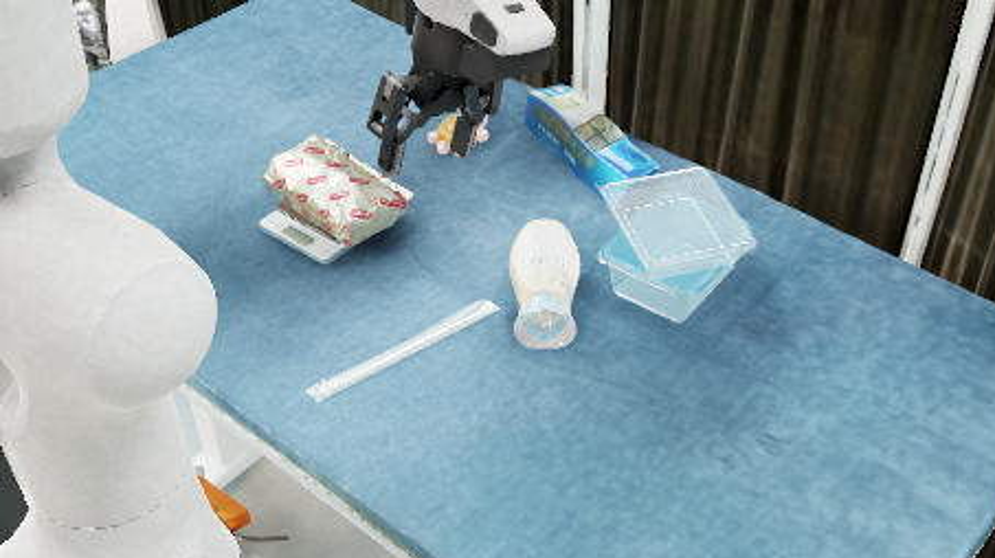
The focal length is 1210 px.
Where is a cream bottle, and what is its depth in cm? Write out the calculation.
Pixel: (532, 271)
Opposite edges: (509, 263), (579, 263)
Size in pixels = 579 - 509 = 70 px
Real size ≈ 7.1 cm
Depth = focal length * real size / size in pixels = 1210 * 7.1 / 70 = 122.7 cm
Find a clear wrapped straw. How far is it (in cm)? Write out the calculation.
Pixel: (438, 335)
Opposite edges: (311, 395), (493, 303)
Size in pixels = sqrt((493 - 311)^2 + (395 - 303)^2) = 204 px
Real size ≈ 20.6 cm
Depth = focal length * real size / size in pixels = 1210 * 20.6 / 204 = 122.2 cm
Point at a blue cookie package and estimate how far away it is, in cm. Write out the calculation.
Pixel: (583, 126)
Opposite edges: (565, 162), (606, 118)
Size in pixels = sqrt((606 - 565)^2 + (162 - 118)^2) = 60 px
Real size ≈ 6.9 cm
Depth = focal length * real size / size in pixels = 1210 * 6.9 / 60 = 139.2 cm
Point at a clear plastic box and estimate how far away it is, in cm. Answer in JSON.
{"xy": [688, 211], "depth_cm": 121.4}
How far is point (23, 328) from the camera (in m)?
0.67
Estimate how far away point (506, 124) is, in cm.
147.9
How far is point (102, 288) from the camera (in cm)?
66.3
